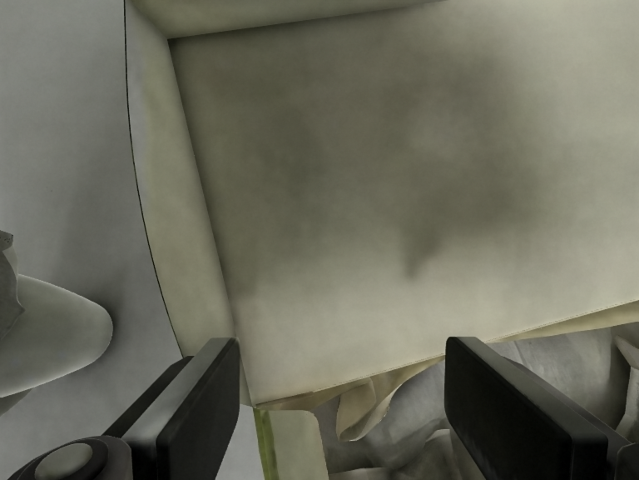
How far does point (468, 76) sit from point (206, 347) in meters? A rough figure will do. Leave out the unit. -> 0.13
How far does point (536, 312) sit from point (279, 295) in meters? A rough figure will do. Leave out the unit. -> 0.10
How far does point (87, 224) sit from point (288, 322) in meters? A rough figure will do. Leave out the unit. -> 0.24
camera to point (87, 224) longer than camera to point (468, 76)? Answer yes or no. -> yes
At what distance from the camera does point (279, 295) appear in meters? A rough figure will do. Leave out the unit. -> 0.11
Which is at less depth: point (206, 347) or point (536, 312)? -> point (206, 347)
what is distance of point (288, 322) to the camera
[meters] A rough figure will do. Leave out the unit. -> 0.11
